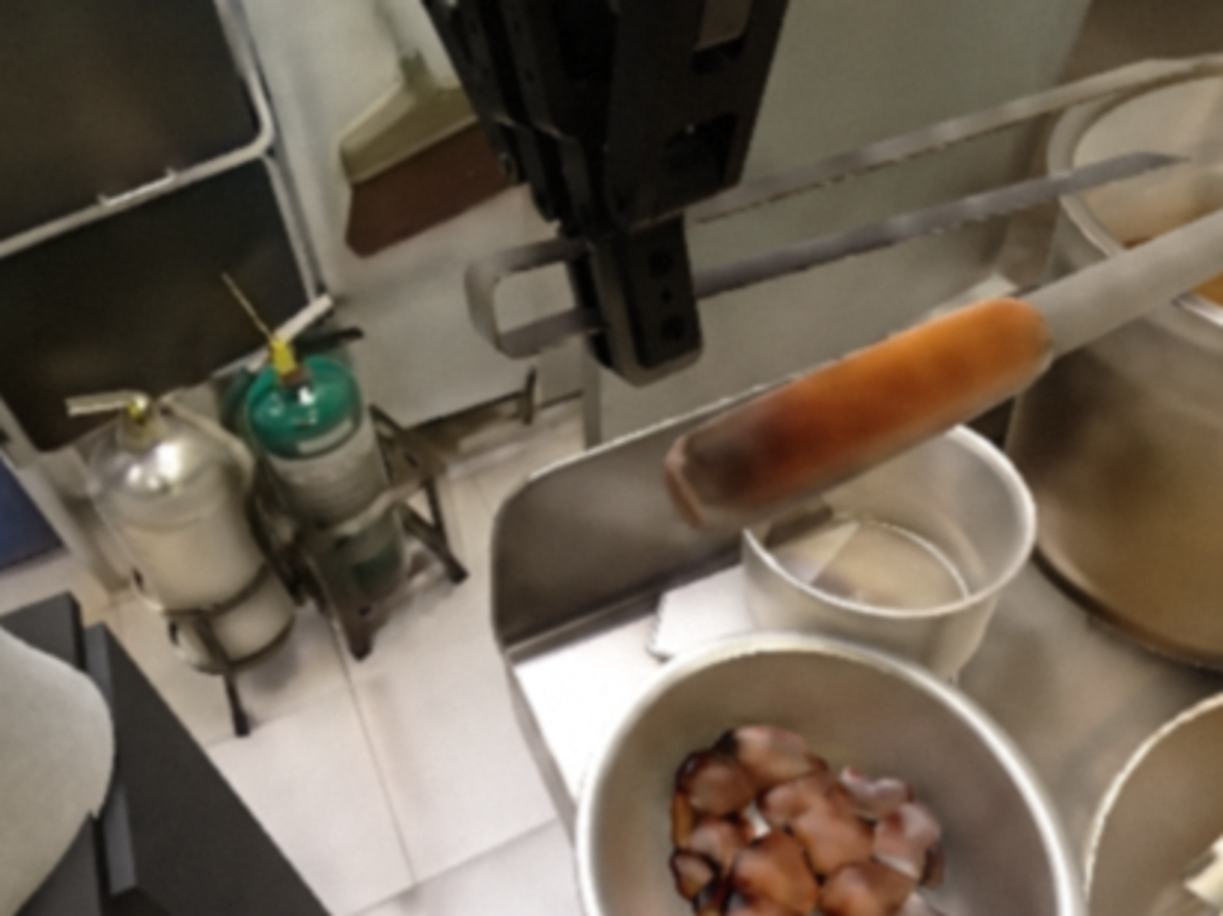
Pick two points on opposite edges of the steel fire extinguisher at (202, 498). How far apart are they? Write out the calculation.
Actual size ≈ 18.4 cm
Opposite edges: (125, 550), (252, 465)
Size in pixels = √((252 − 125)² + (550 − 465)²) = 153 px
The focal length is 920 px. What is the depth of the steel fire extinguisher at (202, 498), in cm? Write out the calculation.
Depth = focal length × actual size ÷ size in pixels = 920 × 18.4 ÷ 153 = 110.6 cm
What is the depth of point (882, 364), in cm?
26.2
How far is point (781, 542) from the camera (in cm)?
49.6
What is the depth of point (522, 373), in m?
1.535
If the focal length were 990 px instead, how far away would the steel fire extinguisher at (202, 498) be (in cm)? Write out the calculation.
Depth = focal length × actual size ÷ size in pixels = 990 × 18.4 ÷ 153 = 119.1 cm
